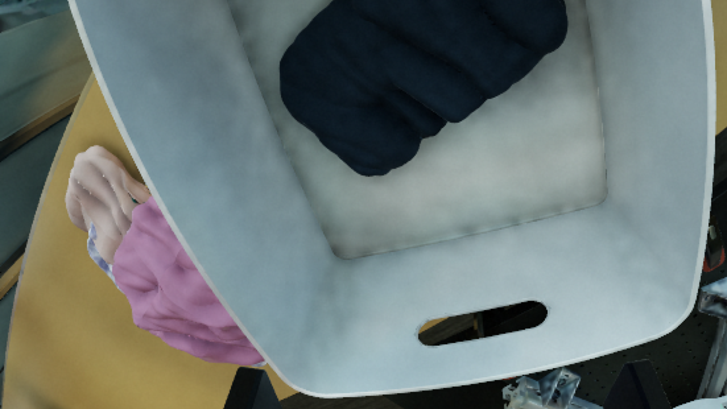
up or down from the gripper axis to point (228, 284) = down
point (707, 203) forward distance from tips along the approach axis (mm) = 92
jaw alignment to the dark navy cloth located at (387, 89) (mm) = 30 to the left; 8 up
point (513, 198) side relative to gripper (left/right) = right
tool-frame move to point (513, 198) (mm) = 76 to the right; 104 down; 252 forward
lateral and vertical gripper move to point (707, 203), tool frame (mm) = 147 to the right; 13 down
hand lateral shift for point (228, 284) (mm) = 127 to the left
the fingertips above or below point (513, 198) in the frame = below
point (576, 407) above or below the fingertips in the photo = below
